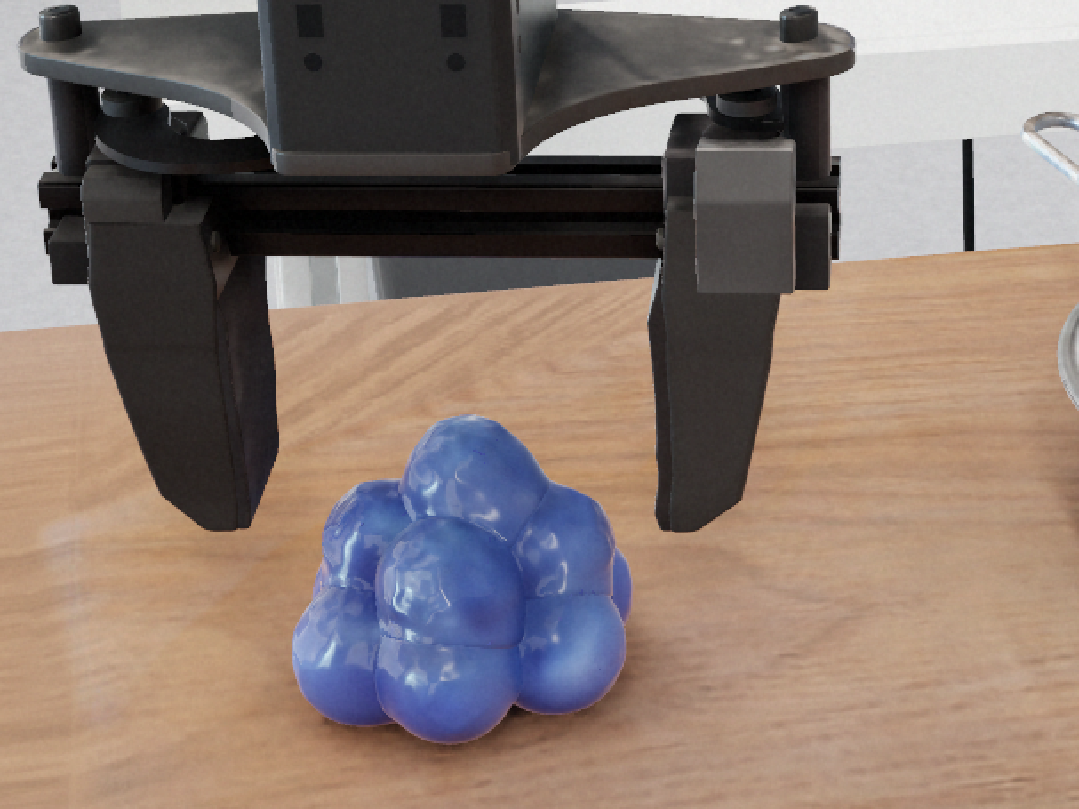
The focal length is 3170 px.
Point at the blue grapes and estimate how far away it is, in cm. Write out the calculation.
Pixel: (519, 559)
Edges: (440, 742), (503, 426)
Size in pixels = √((503 − 440)² + (742 − 426)²) = 322 px
Actual size ≈ 4.2 cm
Distance = focal length × actual size ÷ size in pixels = 3170 × 4.2 ÷ 322 = 41.3 cm
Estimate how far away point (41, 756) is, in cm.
41.6
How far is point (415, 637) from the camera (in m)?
0.408
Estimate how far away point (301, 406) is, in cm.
50.8
